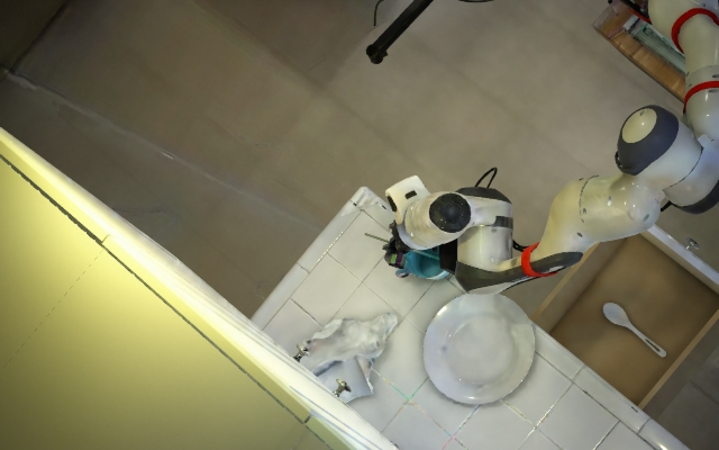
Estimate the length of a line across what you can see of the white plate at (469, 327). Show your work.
Actual size ~ 21.1 cm
Edge pixels: (422, 349), (534, 349)
Size in pixels = 534 - 422 = 112 px
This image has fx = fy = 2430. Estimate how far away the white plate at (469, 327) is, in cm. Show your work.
Depth = focal length * actual size / size in pixels = 2430 * 21.1 / 112 = 457.8 cm
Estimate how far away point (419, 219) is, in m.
4.192
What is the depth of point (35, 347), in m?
3.194
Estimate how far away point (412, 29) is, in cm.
574.3
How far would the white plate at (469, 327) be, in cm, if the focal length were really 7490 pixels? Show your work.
Depth = focal length * actual size / size in pixels = 7490 * 21.1 / 112 = 1411.1 cm
